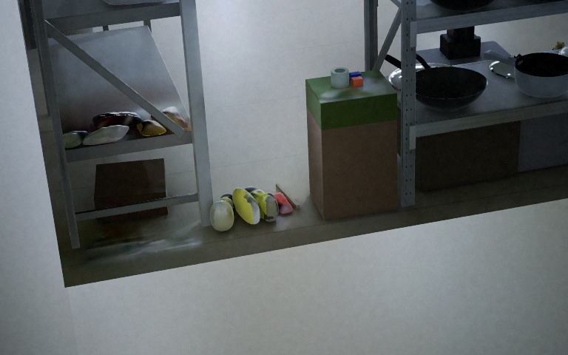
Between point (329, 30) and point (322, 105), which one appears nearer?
point (322, 105)

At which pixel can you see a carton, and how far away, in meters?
[362, 120], 4.149 meters

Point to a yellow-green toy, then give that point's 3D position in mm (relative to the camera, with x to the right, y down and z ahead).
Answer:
(256, 199), at (-108, 85, 4344)

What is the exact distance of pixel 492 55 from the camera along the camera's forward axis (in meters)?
4.520

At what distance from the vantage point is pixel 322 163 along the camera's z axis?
13.769 feet

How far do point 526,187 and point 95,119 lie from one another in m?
1.726

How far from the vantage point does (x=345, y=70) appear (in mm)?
4187

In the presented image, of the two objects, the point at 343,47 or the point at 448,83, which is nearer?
the point at 448,83

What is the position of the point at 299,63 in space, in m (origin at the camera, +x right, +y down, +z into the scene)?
(0.078, -0.588, 5.737)

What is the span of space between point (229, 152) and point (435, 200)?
976mm

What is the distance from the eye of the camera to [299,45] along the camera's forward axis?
5.956m

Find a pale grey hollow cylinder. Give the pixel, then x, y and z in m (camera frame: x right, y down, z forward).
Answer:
(336,80), at (0.198, -0.364, 4.174)

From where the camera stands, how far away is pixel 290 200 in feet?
14.582

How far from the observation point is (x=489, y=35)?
19.528ft

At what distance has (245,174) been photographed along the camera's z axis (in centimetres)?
468.0

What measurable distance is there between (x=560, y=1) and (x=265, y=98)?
169.5 centimetres

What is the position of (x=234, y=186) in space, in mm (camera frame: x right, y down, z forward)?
(-206, 35, 4598)

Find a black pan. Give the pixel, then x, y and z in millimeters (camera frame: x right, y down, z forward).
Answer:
[453,89], at (678, -353, 4453)

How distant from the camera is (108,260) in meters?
4.130

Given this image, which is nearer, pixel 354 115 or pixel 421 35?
pixel 354 115

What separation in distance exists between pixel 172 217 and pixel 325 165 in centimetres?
65.7
